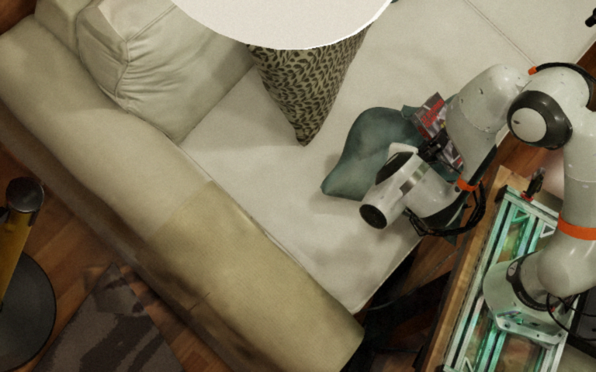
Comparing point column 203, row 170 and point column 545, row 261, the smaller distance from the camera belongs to point column 545, row 261.
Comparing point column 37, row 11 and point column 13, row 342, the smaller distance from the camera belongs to point column 37, row 11.
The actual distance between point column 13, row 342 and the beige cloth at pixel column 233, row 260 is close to 76 cm.
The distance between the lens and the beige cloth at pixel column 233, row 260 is 242 cm.
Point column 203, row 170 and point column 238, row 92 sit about 23 cm from each other.
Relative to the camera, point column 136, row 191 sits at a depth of 242 cm.
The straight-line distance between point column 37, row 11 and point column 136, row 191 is 45 cm.
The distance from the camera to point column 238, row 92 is 278 cm.
